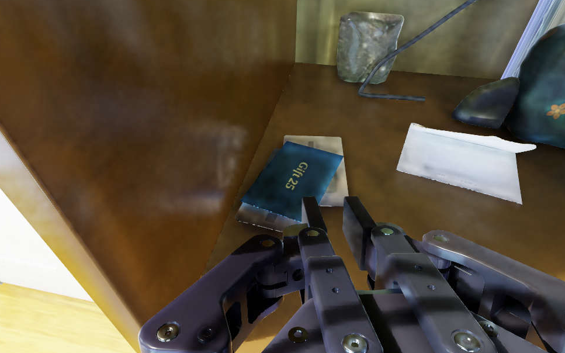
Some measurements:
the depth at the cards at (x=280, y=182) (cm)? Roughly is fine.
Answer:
24 centimetres.
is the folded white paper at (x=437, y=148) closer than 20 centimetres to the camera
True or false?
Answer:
False.
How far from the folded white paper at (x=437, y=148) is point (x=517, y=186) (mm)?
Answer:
67 millimetres.
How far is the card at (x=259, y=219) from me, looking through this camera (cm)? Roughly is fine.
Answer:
22 centimetres.
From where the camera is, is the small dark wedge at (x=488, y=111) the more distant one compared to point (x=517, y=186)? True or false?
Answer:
True.
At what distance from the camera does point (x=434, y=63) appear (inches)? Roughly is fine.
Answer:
16 inches.
